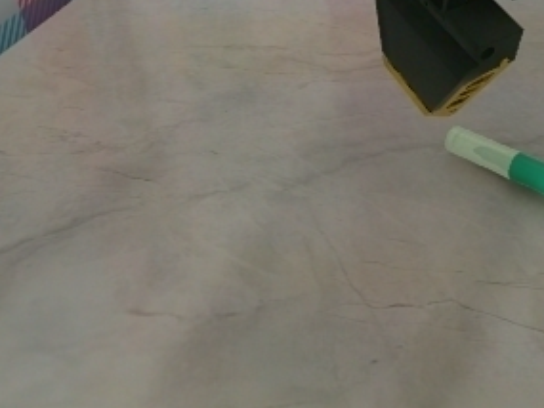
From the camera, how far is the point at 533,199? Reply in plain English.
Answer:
The distance between the lens and the point at 533,199 is 34.7 cm.
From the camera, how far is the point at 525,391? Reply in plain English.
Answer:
The distance between the lens and the point at 525,391 is 26.4 cm.
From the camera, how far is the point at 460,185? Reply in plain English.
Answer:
The distance between the lens and the point at 460,185 is 36.4 cm.
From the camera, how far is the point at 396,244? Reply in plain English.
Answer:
The distance between the lens and the point at 396,244 is 33.6 cm.
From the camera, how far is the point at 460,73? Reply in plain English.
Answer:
The distance between the lens and the point at 460,73 is 23.8 cm.
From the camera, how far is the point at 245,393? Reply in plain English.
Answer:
The distance between the lens and the point at 245,393 is 28.5 cm.
